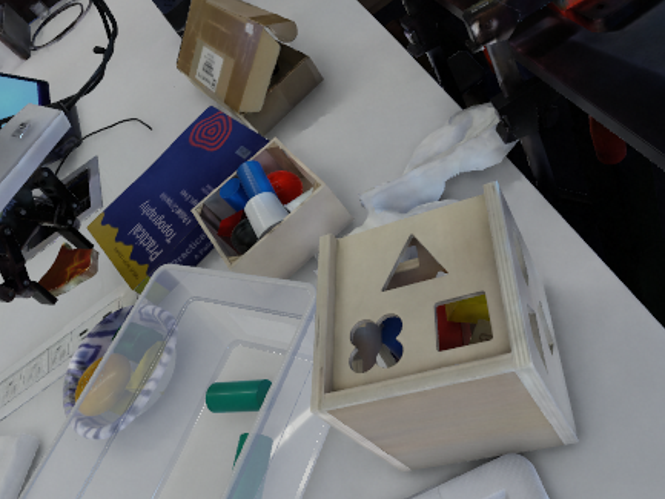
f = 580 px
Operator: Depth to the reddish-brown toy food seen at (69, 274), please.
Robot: 67.7 cm
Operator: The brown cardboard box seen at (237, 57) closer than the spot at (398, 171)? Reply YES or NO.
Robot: NO
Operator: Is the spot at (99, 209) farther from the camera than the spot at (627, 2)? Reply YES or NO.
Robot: YES
